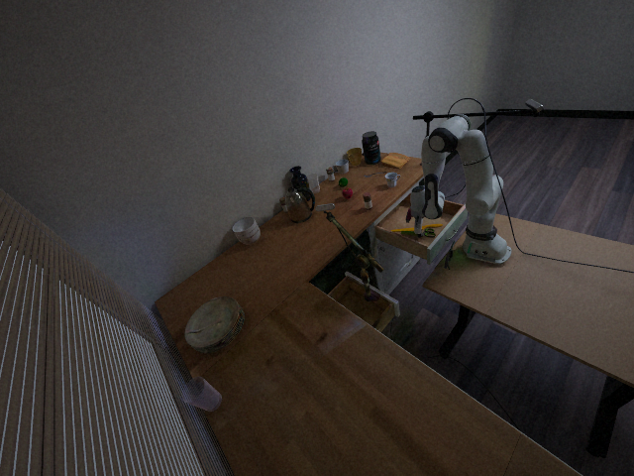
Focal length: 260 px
Question: From the camera, how far is the black protein powder tub @ [369, 146]?
Answer: Looks like 1.98 m.

Question: Compute the depth of pixel [388, 19] in camera coordinates.
Answer: 1.98 m from the camera.

Question: The translucent cup @ [193, 397] — depth?
Answer: About 0.97 m from the camera.

Question: the silver kettle @ [300, 205] or pixel [108, 32] nearer to camera
Answer: Should be pixel [108, 32].

Question: What's the camera depth reading for pixel [371, 137]?
Answer: It's about 1.95 m away.

Question: what is distance of pixel [330, 50] to the camera
Answer: That's 1.74 m.

Question: Please compare pixel [458, 215] and pixel [421, 32] and say which is nearer to the camera.
Answer: That would be pixel [458, 215].

Question: how far away is the black protein powder tub @ [369, 146] from the silver kettle @ [300, 205]
Answer: Straight line: 0.79 m.

